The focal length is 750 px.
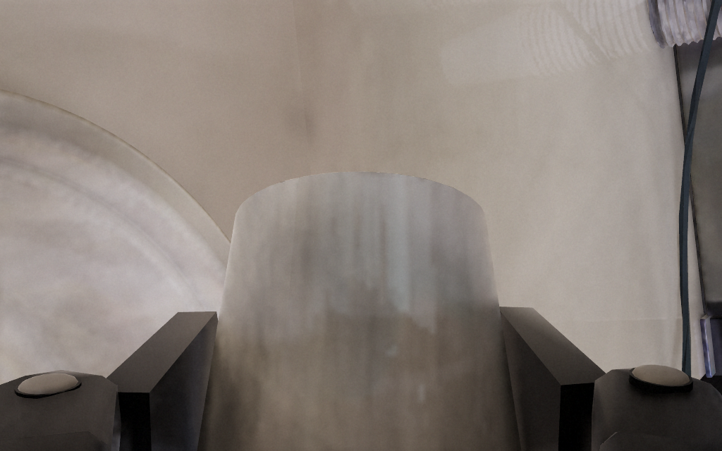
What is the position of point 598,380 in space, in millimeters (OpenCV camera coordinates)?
(23, 15, 72)

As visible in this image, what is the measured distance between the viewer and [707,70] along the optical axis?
86.2cm

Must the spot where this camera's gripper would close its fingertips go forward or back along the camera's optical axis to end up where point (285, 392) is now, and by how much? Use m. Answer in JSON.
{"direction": "back", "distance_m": 0.033}

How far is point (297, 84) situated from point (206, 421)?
0.686 feet

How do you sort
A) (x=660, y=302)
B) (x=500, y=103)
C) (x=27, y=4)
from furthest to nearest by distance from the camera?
(x=660, y=302) → (x=500, y=103) → (x=27, y=4)

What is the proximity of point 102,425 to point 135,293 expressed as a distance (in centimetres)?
11.6

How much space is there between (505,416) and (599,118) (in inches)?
22.07

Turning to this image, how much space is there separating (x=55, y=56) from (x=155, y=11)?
4.1cm

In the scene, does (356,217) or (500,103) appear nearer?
(356,217)

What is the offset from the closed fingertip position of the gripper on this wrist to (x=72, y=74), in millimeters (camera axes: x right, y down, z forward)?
(-78, -64, 88)

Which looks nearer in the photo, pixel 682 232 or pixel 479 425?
pixel 479 425

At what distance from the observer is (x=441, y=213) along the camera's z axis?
9.7 centimetres

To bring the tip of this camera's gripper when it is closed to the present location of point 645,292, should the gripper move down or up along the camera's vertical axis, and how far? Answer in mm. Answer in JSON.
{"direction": "down", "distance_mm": 37}

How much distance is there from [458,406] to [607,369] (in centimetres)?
51.8

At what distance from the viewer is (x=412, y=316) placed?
8.8 centimetres

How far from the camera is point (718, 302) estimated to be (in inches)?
34.15

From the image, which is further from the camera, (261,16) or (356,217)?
(261,16)

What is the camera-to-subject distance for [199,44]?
247mm

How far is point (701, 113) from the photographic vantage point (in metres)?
0.868

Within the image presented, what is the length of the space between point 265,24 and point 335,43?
43 millimetres

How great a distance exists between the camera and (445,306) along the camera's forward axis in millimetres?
91

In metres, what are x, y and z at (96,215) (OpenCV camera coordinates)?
(-0.055, -0.002, 0.156)

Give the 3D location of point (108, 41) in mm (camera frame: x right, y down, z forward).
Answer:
(-73, -53, 217)

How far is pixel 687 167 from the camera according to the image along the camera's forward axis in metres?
0.818

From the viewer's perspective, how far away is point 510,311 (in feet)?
0.361

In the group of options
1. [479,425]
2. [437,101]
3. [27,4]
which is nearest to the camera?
[479,425]

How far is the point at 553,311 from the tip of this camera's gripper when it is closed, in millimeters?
391
